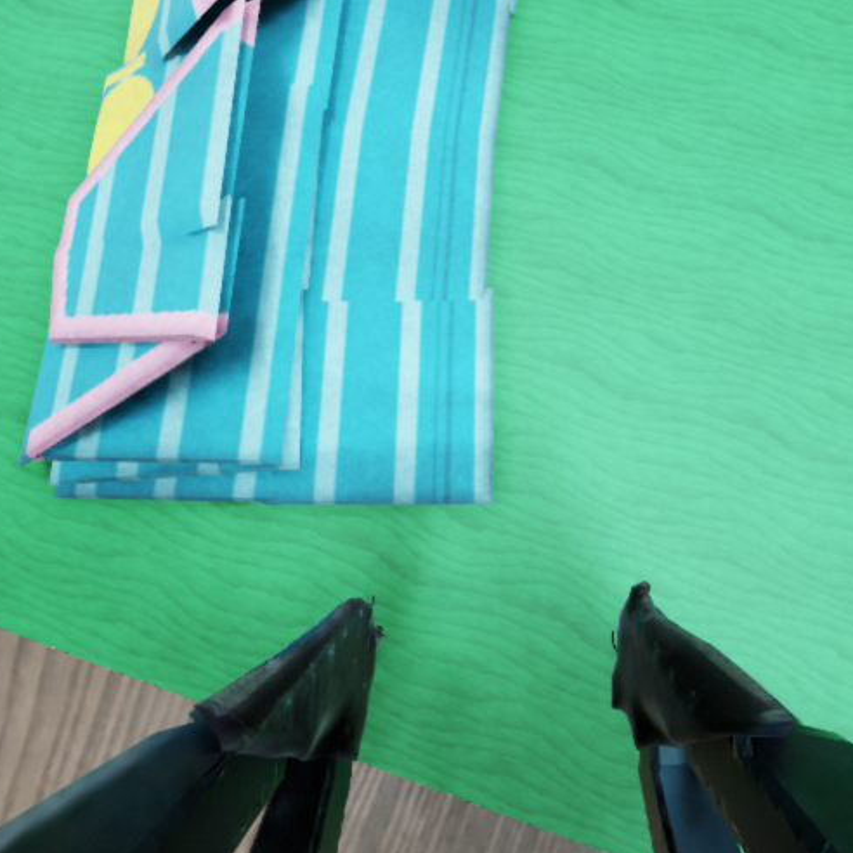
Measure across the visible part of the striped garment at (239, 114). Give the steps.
Actual span ≈ 14.3 cm
Edge pixels: (100, 105), (495, 133)
Span in the image = √((495 - 100)² + (133 - 105)²) = 396 px
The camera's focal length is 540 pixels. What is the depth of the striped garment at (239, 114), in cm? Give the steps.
Depth = focal length × actual span / span in the image = 540 × 14.3 / 396 = 19.5 cm
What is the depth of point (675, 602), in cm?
17.1
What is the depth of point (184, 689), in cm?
16.6
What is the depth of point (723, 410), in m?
0.185
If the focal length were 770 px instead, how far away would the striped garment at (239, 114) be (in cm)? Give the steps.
Depth = focal length × actual span / span in the image = 770 × 14.3 / 396 = 27.8 cm
